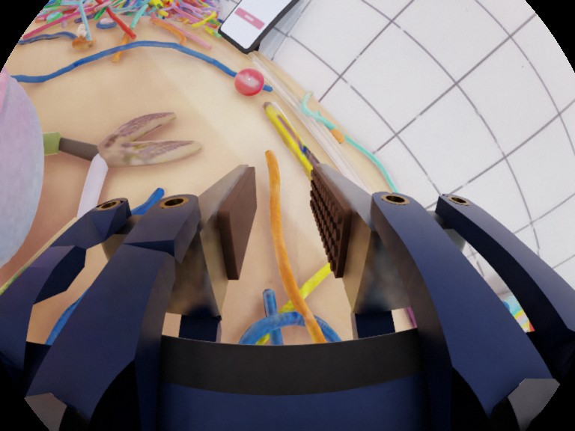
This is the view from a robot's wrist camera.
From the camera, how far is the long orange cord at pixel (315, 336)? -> The photo places the long orange cord at pixel (315, 336) at a depth of 0.104 m.
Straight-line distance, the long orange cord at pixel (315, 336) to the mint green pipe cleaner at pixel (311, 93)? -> Taking depth into account, the long orange cord at pixel (315, 336) and the mint green pipe cleaner at pixel (311, 93) are 0.253 m apart.
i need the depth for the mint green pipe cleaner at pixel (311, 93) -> The camera sees the mint green pipe cleaner at pixel (311, 93) at a depth of 0.240 m.
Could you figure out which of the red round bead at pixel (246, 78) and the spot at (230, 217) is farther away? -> Of the pair the red round bead at pixel (246, 78) and the spot at (230, 217), the one farther out is the red round bead at pixel (246, 78).
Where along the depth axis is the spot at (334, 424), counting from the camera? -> The spot at (334, 424) is at a depth of 0.011 m.
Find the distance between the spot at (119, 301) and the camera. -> The estimated depth of the spot at (119, 301) from the camera is 0.015 m.
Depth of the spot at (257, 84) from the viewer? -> In camera coordinates, the spot at (257, 84) has a depth of 0.173 m.
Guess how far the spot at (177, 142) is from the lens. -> From the lens, the spot at (177, 142) is about 0.119 m away.
